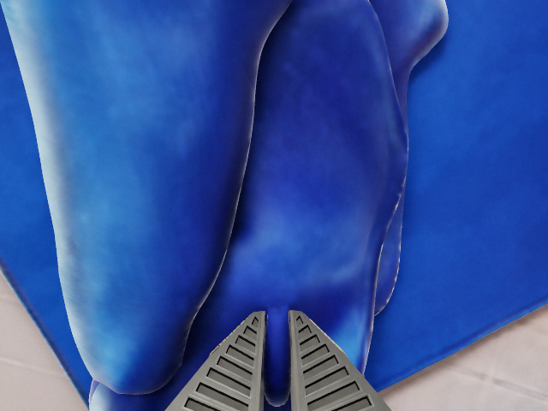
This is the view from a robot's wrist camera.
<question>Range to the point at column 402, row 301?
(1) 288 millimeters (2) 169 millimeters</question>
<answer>2</answer>
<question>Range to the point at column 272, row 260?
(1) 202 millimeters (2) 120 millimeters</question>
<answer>2</answer>
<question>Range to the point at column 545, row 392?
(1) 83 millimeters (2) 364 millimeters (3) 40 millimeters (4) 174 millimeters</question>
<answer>4</answer>
